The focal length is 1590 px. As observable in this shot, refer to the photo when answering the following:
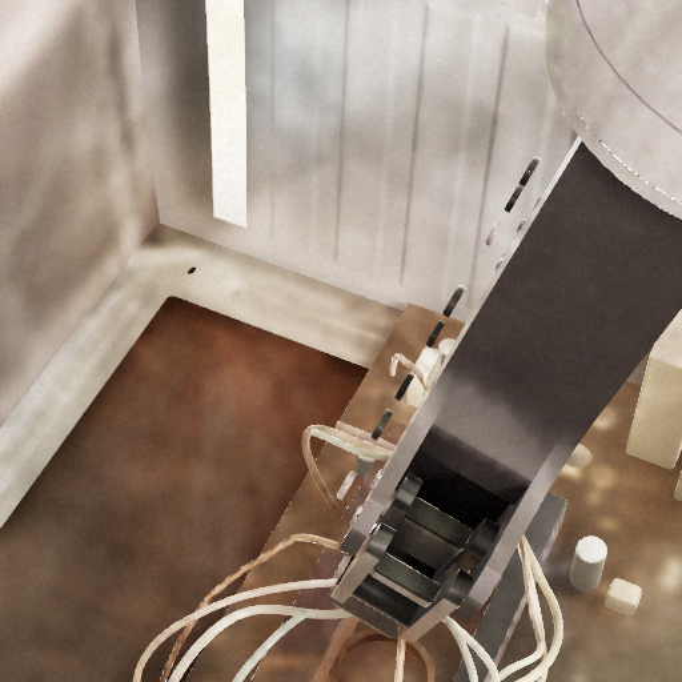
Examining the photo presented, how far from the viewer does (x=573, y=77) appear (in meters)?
0.212

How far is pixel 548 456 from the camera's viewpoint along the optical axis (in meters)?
0.261

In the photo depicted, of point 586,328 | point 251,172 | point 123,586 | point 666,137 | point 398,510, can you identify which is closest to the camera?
point 666,137

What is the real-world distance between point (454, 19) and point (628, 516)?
0.133m

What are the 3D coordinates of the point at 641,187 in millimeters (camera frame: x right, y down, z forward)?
(40, -20, 212)

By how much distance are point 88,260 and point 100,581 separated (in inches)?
3.61

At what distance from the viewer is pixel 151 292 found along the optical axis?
1.503ft

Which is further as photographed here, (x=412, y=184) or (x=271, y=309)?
(x=271, y=309)

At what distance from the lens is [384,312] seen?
454 millimetres

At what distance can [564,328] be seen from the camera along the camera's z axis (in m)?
0.244

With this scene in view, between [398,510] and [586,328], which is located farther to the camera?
[398,510]

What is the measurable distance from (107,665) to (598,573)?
0.122m

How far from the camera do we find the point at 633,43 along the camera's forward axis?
0.200 metres

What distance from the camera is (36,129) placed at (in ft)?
1.278

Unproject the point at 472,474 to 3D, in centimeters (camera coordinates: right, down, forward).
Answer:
(2.2, 2.3, 26.8)

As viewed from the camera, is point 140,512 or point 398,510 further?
point 140,512

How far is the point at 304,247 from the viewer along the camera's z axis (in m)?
0.453

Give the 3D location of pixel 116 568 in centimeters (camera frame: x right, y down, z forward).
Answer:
(-5.7, 5.8, 40.7)

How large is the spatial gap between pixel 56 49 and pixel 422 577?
17.6 centimetres

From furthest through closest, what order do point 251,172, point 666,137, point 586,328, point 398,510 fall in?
point 251,172 → point 398,510 → point 586,328 → point 666,137

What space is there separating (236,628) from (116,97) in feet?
0.471

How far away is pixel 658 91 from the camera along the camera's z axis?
200 millimetres

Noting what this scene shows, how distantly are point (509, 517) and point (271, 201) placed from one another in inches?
7.83
